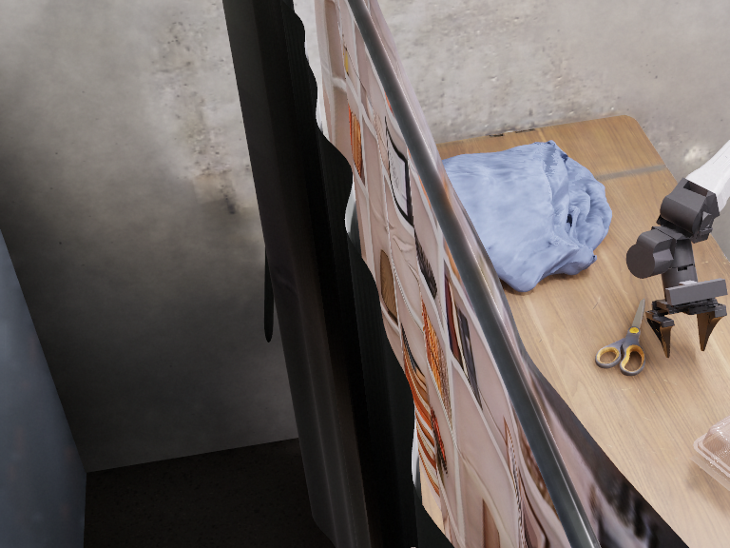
point (x=664, y=409) distance from viewpoint (feet)	6.4
lens-to-point (x=349, y=94) distance (feet)	5.6
point (x=181, y=237) range from camera (feet)	8.8
farther object (point (x=296, y=451) | point (x=251, y=208))	point (x=296, y=451)
point (x=405, y=128) depth value (feet)	3.8
